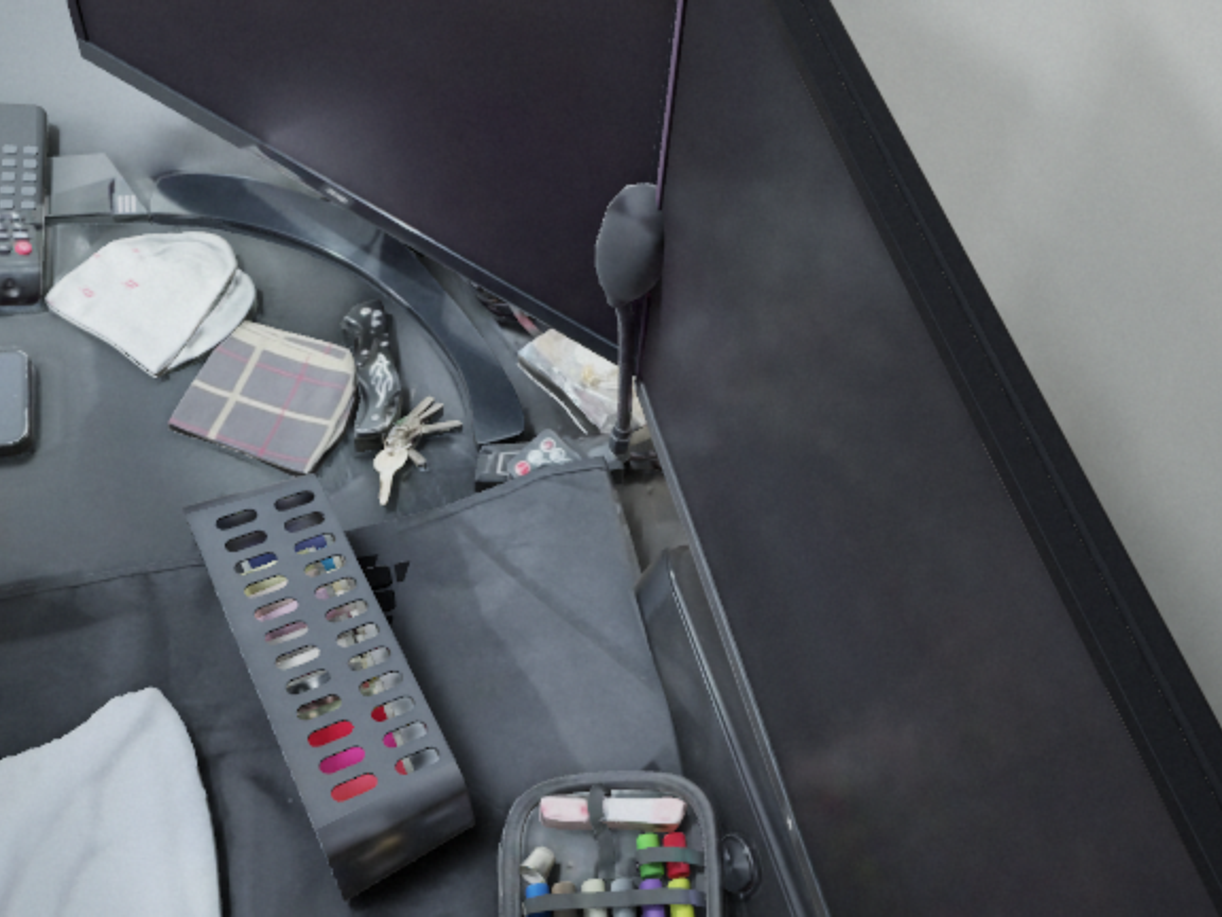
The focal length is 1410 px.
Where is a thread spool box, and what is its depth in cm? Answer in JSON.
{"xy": [433, 818], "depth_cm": 77.2}
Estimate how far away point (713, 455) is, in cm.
80.1
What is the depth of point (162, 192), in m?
1.094
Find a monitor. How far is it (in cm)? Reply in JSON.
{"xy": [993, 739], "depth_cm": 51.1}
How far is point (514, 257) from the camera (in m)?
0.944
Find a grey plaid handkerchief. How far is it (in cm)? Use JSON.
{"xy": [295, 431], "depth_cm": 98.6}
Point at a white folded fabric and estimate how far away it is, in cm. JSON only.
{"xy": [109, 296], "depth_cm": 102.4}
